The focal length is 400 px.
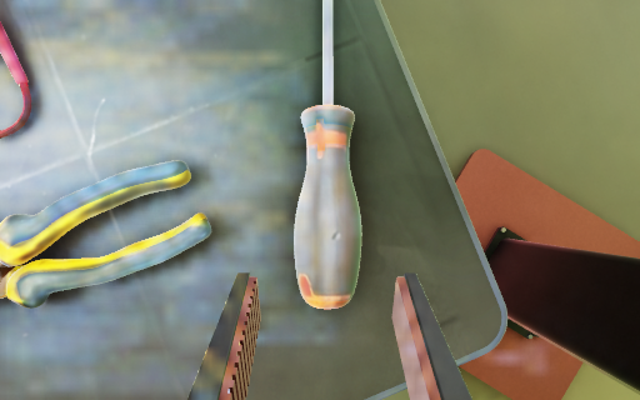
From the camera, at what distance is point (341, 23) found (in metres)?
0.24

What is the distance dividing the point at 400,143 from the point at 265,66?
0.310ft

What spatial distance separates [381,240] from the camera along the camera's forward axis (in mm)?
240

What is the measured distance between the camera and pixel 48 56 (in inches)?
9.56

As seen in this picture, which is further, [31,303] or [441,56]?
[441,56]

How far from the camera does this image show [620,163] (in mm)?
974

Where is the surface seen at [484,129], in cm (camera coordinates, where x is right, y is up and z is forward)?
(40.4, 17.4, 97.6)

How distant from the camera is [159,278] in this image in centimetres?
23.9

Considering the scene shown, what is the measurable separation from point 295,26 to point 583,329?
55.9 centimetres

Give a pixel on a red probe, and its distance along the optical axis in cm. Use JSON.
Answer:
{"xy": [11, 56], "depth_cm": 23.6}

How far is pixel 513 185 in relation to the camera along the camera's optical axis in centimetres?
93.3

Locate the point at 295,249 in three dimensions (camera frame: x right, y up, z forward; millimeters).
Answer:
(-13, -27, 215)

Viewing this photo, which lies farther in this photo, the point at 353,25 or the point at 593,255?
the point at 593,255

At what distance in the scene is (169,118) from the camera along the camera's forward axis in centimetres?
24.2

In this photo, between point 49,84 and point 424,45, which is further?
point 424,45

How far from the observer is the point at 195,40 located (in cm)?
24.3

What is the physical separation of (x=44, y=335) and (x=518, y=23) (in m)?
1.12

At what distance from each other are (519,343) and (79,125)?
991 millimetres
